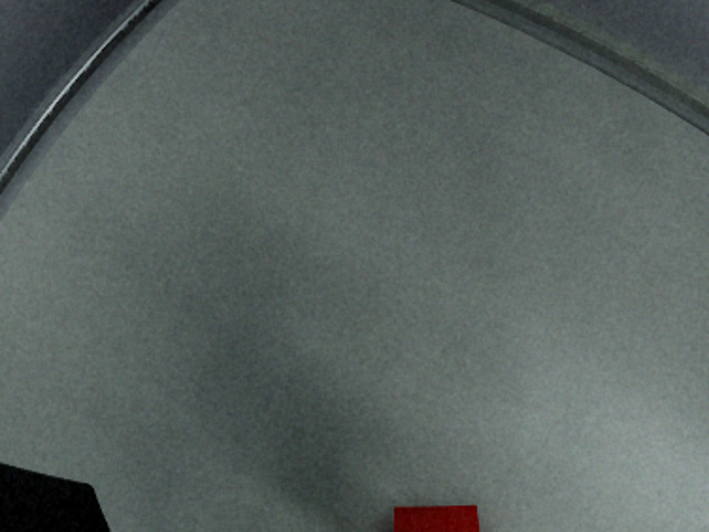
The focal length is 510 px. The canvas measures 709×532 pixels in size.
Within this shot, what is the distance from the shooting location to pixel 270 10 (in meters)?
0.211

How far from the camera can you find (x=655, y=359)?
150 mm

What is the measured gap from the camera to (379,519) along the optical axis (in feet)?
0.475

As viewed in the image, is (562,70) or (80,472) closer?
(80,472)

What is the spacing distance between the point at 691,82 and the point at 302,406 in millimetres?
213

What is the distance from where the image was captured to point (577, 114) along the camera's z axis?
0.180 m

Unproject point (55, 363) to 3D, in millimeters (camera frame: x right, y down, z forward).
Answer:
(-114, 36, 171)

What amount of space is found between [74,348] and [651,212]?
220 mm

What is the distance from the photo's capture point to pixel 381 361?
16.0 cm

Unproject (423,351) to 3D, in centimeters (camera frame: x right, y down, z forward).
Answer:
(2.2, 2.7, 15.9)

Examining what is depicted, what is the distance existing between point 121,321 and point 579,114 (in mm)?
189

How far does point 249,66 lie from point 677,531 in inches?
9.42

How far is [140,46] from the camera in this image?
213 mm

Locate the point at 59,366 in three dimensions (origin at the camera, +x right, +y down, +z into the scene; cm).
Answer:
(-11.2, 3.7, 17.0)

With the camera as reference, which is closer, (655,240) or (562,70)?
(655,240)

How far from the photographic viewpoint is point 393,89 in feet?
0.625

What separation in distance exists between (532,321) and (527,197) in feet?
0.147

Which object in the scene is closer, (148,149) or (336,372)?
(336,372)

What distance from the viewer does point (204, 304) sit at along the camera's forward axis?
0.172 meters

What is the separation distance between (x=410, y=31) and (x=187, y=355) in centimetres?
15.4

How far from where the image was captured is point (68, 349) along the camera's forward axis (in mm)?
172
